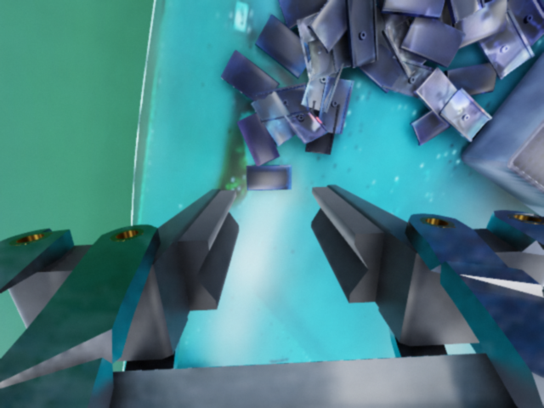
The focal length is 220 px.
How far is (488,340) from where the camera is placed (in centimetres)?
2.3

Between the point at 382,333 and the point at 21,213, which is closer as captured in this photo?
the point at 21,213

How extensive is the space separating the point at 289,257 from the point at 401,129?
4.25 inches

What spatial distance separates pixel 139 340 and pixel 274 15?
0.143m

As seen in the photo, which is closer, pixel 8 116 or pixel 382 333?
pixel 8 116

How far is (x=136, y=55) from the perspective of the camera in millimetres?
113

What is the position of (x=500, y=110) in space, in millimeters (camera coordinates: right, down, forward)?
(130, -53, 122)

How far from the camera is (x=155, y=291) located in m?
0.044

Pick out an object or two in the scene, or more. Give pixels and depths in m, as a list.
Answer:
- loose cover (282, 181): 0.132 m

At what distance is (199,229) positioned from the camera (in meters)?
0.060

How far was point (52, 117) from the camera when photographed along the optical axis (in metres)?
0.120

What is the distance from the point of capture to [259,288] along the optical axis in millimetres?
159

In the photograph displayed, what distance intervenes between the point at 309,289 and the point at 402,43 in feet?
0.521

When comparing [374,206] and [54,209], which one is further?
[54,209]

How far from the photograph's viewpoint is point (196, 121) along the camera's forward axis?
0.403 ft

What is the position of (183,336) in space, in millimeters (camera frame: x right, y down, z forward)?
(-70, 105, 170)

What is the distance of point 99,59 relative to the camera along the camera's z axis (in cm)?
11.3

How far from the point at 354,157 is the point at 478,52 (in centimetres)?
8.4
